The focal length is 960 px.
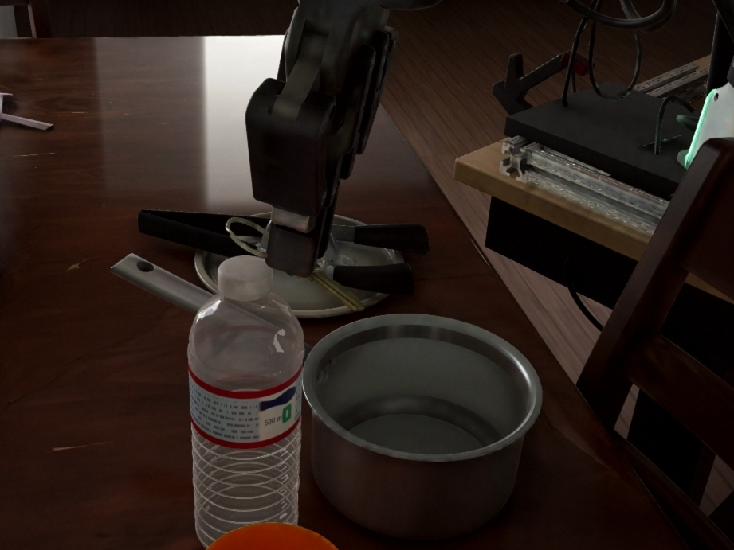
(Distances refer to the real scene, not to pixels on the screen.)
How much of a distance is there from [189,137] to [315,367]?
0.578 metres

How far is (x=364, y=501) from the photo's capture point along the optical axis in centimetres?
59.1

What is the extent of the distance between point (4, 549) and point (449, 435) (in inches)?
11.94

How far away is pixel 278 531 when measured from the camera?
49.8cm

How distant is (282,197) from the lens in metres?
0.369

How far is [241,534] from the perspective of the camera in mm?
493

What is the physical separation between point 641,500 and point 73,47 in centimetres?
107.4

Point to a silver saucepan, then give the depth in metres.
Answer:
(442, 392), 0.706 metres

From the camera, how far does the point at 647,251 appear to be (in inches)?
28.63

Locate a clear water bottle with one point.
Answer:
(249, 409)

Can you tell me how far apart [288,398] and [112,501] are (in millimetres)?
174

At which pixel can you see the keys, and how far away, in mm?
(338,290), 433 mm

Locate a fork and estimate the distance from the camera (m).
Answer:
(24, 120), 1.128 m

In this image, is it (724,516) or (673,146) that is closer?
(673,146)

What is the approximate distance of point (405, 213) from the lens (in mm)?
995

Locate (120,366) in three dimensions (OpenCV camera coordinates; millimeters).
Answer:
(-191, 71, 741)

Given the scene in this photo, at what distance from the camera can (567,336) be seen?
2186mm

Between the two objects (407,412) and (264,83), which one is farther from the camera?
(407,412)

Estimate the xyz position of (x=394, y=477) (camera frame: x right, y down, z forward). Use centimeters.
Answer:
(1.6, 12.1, 57.2)

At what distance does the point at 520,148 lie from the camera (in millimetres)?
1032

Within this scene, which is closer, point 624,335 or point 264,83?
point 264,83
